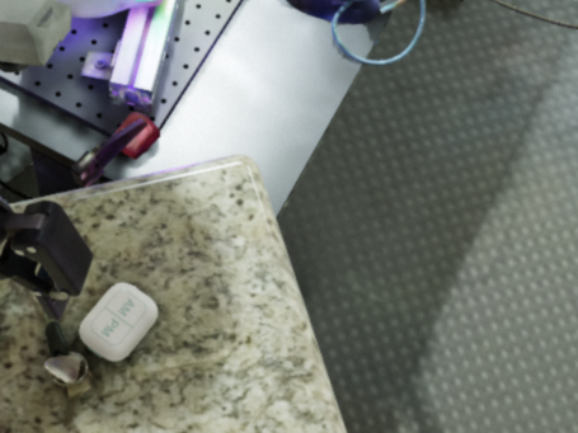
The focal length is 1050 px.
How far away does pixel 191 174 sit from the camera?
887 mm

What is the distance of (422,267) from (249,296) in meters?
1.13

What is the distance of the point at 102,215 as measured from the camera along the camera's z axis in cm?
86.1

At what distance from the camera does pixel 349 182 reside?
2.00m

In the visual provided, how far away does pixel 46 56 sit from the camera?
0.54 m

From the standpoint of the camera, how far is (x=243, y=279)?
85.5 cm

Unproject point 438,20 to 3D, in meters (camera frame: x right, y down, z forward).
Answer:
(0.303, -0.395, 2.172)

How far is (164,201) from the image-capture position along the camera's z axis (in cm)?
87.4

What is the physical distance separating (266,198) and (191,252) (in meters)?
0.08

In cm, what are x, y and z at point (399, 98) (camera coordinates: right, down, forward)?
(21.6, -23.0, 208.6)

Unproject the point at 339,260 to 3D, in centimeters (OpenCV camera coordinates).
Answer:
(9.3, 8.2, 193.0)

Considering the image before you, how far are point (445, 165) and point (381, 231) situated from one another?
7.64 inches

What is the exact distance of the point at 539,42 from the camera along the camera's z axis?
2.18 m

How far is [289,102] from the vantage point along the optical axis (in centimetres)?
119.2

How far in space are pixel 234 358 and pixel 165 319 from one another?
0.06m

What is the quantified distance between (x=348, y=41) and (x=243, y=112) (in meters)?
0.16

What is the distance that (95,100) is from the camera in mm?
1145
